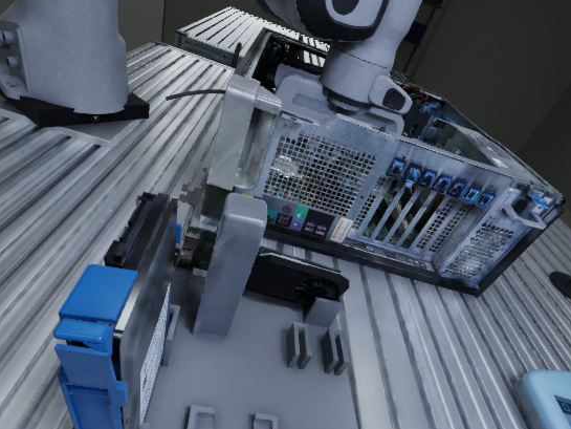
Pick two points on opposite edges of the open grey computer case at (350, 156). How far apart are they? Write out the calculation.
Physical size ≈ 42.6 cm
Endpoints: (219, 121), (561, 214)
Size in pixels = √((561 - 219)² + (214 - 121)²) = 354 px
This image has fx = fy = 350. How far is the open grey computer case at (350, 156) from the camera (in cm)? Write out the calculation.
Depth = focal length · physical size / size in pixels = 350 · 42.6 / 354 = 42.1 cm
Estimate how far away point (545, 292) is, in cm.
59.5
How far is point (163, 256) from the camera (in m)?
0.170
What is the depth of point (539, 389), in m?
0.357
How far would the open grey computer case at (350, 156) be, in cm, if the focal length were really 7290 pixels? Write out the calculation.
Depth = focal length · physical size / size in pixels = 7290 · 42.6 / 354 = 877.3 cm
